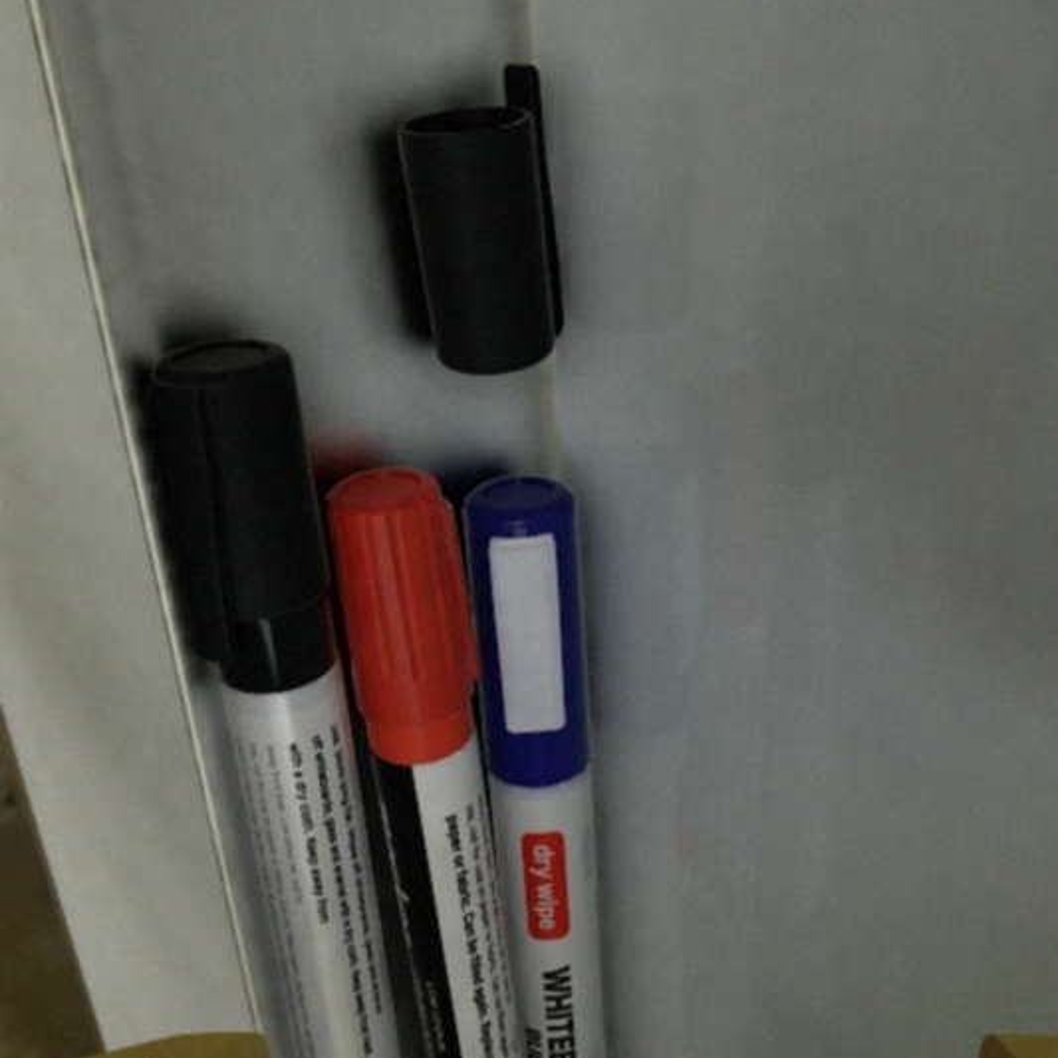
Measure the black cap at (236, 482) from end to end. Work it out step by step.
Physical size ≈ 3.3 cm
Edge pixels: (212, 341), (259, 619)
Apparent size = √((259 - 212)² + (619 - 341)²) = 282 px
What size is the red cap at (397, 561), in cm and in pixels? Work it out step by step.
Physical size ≈ 3.5 cm
Edge pixels: (382, 468), (425, 726)
Apparent size = √((425 - 382)² + (726 - 468)²) = 262 px
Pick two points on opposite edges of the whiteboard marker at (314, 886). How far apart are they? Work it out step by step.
Physical size ≈ 1.5 cm
Edge pixels: (262, 896), (373, 875)
Apparent size = √((373 - 262)² + (896 - 875)²) = 113 px
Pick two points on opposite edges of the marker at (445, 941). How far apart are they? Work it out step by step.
Physical size ≈ 1.5 cm
Edge pixels: (407, 947), (504, 933)
Apparent size = √((504 - 407)² + (947 - 933)²) = 98 px
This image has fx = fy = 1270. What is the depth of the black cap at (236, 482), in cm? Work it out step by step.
Depth = focal length · physical size / apparent size = 1270 · 3.3 / 282 = 14.9 cm
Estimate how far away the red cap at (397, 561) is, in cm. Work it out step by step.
Depth = focal length · physical size / apparent size = 1270 · 3.5 / 262 = 17.0 cm
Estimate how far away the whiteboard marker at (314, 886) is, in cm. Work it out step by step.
Depth = focal length · physical size / apparent size = 1270 · 1.5 / 113 = 16.9 cm
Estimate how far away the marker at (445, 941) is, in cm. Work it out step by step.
Depth = focal length · physical size / apparent size = 1270 · 1.5 / 98 = 19.4 cm
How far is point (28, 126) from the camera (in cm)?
40.5
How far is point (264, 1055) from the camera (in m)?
0.09
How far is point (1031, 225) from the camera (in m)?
0.11
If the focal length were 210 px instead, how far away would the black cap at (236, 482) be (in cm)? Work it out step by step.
Depth = focal length · physical size / apparent size = 210 · 3.3 / 282 = 2.5 cm
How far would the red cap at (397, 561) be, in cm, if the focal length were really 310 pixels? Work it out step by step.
Depth = focal length · physical size / apparent size = 310 · 3.5 / 262 = 4.1 cm
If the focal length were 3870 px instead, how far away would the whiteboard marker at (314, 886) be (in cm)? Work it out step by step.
Depth = focal length · physical size / apparent size = 3870 · 1.5 / 113 = 51.4 cm
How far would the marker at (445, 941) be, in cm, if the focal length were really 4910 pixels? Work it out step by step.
Depth = focal length · physical size / apparent size = 4910 · 1.5 / 98 = 75.2 cm
